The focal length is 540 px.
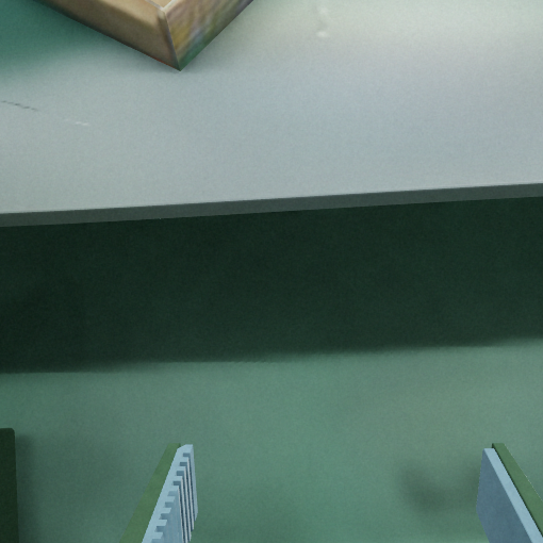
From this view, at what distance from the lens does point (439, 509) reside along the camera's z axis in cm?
100.9

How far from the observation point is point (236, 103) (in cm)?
50.1

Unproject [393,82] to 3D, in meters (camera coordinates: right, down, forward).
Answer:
(0.115, -0.177, 0.497)

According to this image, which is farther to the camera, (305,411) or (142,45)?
(305,411)

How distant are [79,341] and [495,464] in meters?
1.089

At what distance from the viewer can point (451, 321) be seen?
1093 millimetres

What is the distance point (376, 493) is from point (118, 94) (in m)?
0.857

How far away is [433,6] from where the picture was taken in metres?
0.515

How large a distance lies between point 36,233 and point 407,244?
2.616 ft

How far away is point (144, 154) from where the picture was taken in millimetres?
494

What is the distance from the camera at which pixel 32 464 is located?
107.8cm

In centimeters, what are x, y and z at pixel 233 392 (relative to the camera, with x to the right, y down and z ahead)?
(-7.4, 24.3, 108.6)

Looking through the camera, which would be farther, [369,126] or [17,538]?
[17,538]

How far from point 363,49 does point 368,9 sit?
4.5cm

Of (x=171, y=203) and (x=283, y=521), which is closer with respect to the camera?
(x=171, y=203)

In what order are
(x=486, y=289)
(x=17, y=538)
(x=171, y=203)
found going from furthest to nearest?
(x=486, y=289) > (x=17, y=538) > (x=171, y=203)

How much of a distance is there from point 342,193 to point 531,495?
14.40 inches

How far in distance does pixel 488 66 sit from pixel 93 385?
0.932 metres

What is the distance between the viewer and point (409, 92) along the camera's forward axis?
494 mm

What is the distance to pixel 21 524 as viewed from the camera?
105.2 cm

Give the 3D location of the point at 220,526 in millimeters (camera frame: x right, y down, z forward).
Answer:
(-95, 486, 1028)

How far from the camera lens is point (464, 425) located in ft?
3.421

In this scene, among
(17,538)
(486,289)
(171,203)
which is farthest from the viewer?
(486,289)
